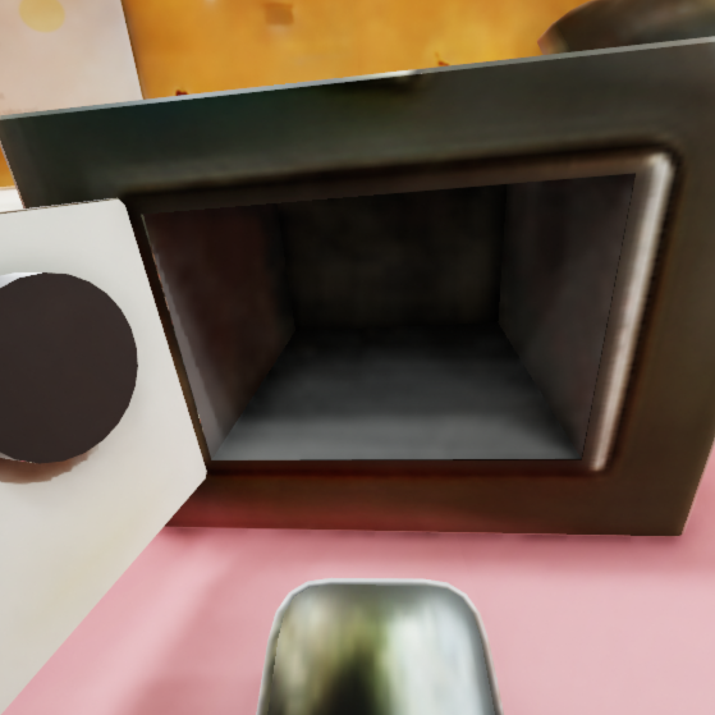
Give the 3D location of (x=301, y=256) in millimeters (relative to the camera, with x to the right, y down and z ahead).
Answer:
(-36, -65, 271)

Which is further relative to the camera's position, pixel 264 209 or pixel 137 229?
pixel 264 209

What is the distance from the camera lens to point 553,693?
116 millimetres

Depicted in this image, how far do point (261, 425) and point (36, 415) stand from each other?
0.328 ft

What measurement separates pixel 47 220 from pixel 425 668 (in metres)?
0.125

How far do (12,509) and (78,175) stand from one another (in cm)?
9.1

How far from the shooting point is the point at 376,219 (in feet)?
0.845

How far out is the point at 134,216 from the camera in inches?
4.92

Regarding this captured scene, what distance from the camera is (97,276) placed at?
0.113m

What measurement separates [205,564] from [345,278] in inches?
7.12

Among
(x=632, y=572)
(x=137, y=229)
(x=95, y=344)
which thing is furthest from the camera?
(x=632, y=572)

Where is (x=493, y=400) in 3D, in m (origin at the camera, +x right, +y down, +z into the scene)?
(0.060, 0.019, 0.188)

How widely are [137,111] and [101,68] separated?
0.520 m

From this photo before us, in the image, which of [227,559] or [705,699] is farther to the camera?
[227,559]

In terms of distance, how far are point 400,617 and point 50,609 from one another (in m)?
0.087

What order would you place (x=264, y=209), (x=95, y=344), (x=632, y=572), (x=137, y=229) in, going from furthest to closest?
(x=264, y=209), (x=632, y=572), (x=137, y=229), (x=95, y=344)

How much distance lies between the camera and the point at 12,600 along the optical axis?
0.304 ft

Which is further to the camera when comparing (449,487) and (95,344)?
(449,487)

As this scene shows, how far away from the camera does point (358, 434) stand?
17.2cm

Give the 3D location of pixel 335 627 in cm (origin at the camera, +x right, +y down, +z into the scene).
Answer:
(-0.4, 5.1, 7.8)

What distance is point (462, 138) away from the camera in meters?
0.109

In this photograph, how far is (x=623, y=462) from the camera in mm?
146

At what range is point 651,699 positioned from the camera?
0.114 m
